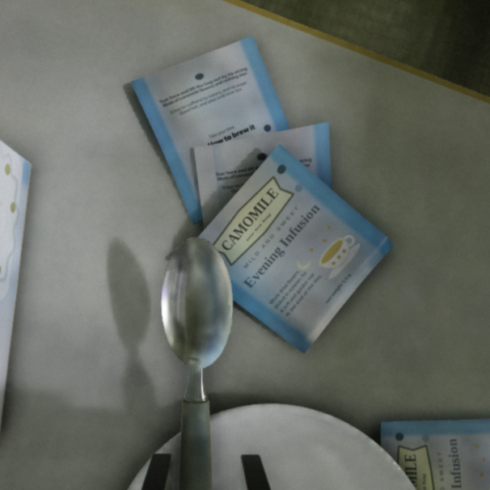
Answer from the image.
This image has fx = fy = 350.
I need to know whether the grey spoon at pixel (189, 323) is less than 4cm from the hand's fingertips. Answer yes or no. no
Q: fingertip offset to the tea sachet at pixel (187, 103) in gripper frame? 0.9cm to the left, then 16.2cm up, then 2.9cm forward
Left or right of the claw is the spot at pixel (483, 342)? right
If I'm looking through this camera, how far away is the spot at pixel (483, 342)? 16.8cm
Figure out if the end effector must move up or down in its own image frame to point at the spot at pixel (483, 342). up
